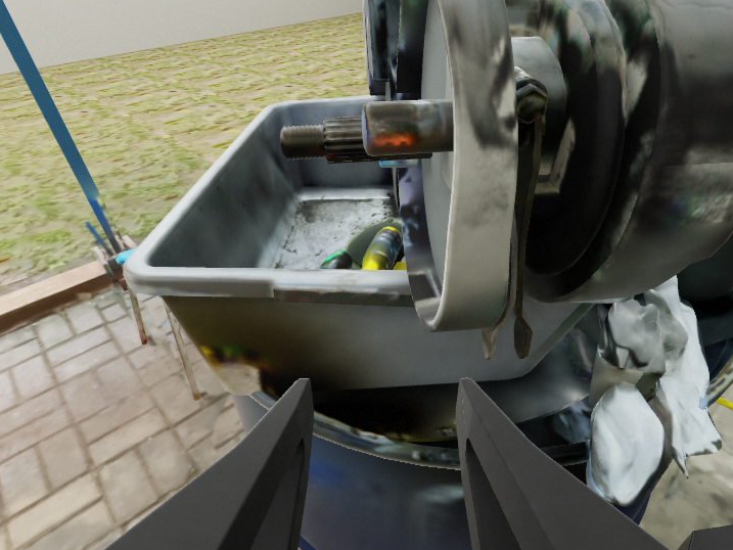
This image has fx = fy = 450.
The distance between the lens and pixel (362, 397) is 33cm.
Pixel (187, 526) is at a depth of 6cm.
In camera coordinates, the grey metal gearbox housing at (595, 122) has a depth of 13cm.
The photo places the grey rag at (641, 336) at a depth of 28cm.
